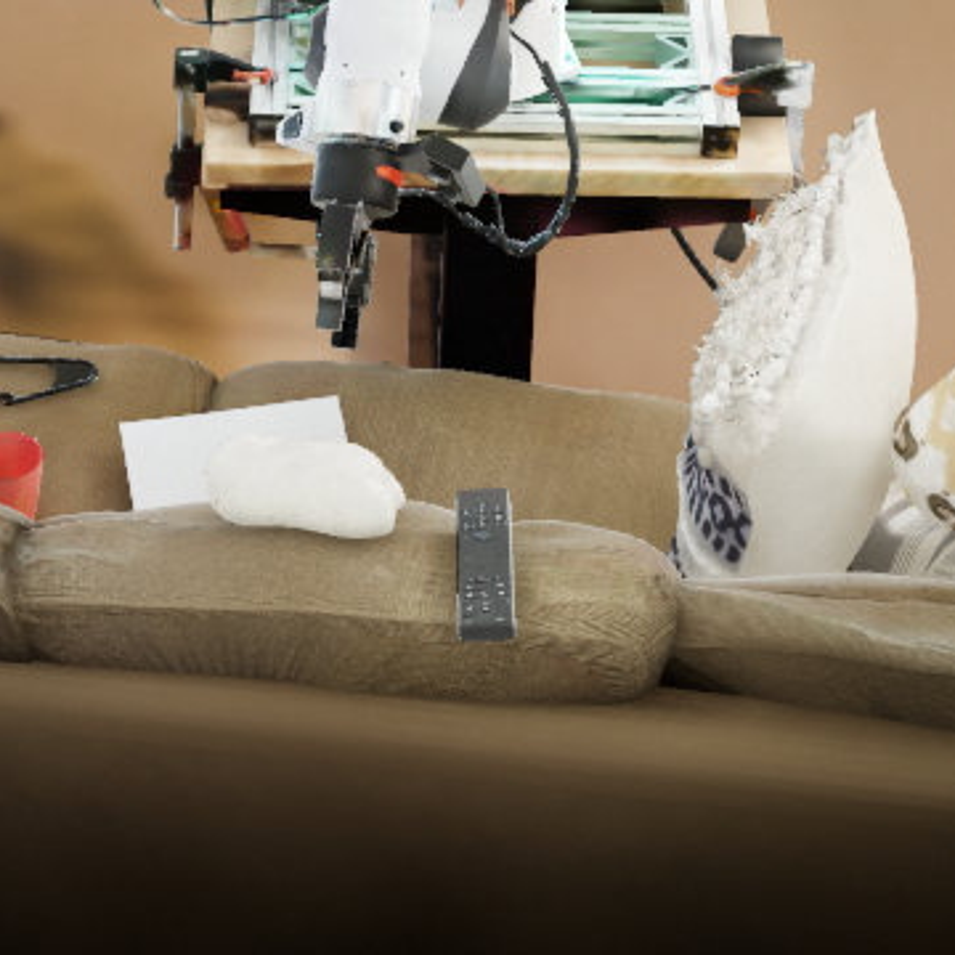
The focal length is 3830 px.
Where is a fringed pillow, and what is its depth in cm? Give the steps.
Pixel: (786, 380)
Edges: (708, 333), (915, 363)
Span in the image = √((915 - 708)² + (363 - 333)²) = 209 px
True span ≈ 19.6 cm
Distance = focal length × true span / span in the image = 3830 × 19.6 / 209 = 359.2 cm
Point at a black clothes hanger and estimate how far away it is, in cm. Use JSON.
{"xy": [78, 367], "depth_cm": 405.1}
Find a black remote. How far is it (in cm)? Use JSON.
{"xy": [492, 569], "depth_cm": 313.1}
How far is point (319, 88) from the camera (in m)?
3.259
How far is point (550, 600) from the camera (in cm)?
312.9
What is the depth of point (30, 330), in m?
5.013
